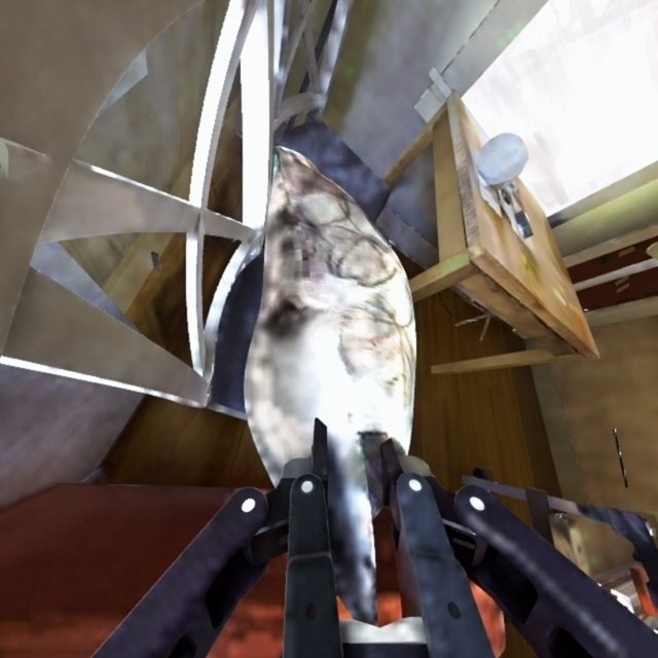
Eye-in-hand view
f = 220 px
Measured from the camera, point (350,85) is 0.943 m away.
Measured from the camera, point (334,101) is 0.994 m away.
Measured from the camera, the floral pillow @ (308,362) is 0.136 m away.
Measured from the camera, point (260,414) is 0.144 m away.
